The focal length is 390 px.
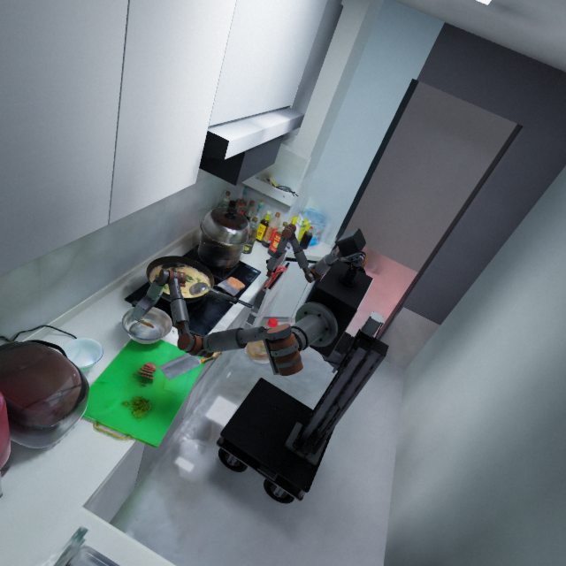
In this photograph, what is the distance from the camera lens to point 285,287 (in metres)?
3.116

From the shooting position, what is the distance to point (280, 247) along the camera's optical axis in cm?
219.6

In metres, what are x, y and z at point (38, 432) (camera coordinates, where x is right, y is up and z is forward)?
(-0.760, -0.463, 1.205)

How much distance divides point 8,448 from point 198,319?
0.960 m

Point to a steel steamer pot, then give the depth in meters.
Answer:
[228, 256], 2.254 meters

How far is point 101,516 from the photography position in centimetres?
157.7

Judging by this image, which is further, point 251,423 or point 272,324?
point 272,324

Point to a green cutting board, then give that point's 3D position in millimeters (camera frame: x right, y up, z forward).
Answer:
(102,393), at (-699, -426, 1499)

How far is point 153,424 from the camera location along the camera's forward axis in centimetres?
147.1

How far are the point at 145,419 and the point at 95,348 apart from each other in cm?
36.9

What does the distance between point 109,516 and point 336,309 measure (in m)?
1.355

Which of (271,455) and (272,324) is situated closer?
(271,455)

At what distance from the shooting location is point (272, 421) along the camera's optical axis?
2.140m

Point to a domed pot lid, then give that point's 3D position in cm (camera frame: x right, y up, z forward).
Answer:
(222, 217), at (-34.1, 36.6, 218.2)

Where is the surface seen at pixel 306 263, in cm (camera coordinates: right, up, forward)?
(13.6, 11.0, 224.4)

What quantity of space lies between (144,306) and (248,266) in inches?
40.28

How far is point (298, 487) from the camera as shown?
190.3cm

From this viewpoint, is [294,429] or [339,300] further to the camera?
[294,429]

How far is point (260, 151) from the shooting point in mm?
1692

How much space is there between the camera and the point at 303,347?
1.324 metres
